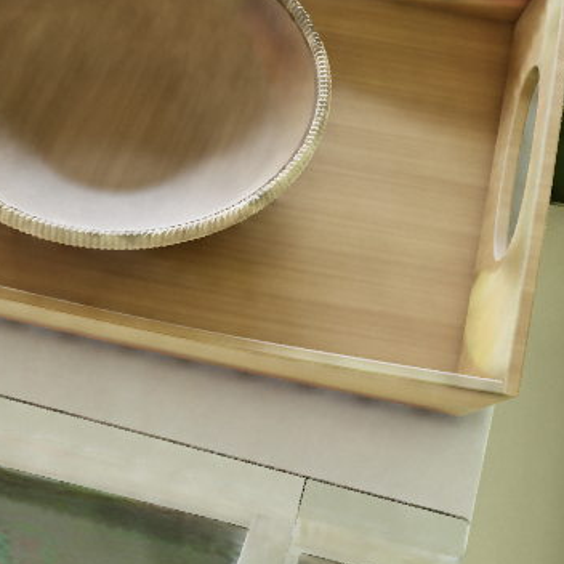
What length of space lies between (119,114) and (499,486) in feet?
1.448

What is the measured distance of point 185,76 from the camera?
3.615ft

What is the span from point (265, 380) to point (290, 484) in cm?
6.8

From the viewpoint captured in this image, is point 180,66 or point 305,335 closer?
point 305,335

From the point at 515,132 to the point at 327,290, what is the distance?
0.165 m

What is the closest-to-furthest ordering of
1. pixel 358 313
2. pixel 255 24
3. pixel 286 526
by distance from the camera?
pixel 286 526, pixel 358 313, pixel 255 24

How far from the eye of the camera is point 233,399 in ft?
3.258

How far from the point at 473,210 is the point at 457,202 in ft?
0.036

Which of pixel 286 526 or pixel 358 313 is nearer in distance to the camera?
pixel 286 526

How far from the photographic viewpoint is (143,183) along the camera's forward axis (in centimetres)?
105.2

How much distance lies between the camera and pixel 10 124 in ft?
3.484

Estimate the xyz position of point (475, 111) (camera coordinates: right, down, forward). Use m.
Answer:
(0.123, -0.109, 1.124)

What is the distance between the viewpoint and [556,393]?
1.379 meters

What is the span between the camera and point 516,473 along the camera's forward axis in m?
1.334

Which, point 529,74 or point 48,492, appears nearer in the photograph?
point 48,492

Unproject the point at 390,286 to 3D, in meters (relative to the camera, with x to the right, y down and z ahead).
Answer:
(0.064, 0.002, 1.040)

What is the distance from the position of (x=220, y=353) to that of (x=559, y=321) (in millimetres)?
515

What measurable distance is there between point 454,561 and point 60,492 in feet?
0.741

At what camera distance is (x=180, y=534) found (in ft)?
3.300

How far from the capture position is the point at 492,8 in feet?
3.833

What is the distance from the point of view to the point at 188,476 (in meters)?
0.962

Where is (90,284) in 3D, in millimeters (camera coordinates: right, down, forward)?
(-111, 1, 1022)

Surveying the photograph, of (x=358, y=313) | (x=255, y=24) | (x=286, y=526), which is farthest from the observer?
(x=255, y=24)
